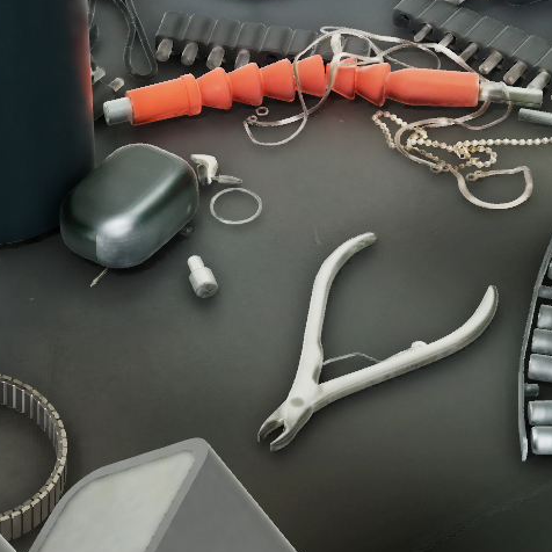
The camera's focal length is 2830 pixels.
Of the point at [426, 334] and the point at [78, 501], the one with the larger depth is the point at [426, 334].
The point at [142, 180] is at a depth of 43 inches.
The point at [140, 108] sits 45 inches from the camera.
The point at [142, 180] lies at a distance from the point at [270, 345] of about 3 inches.
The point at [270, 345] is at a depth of 42 inches.
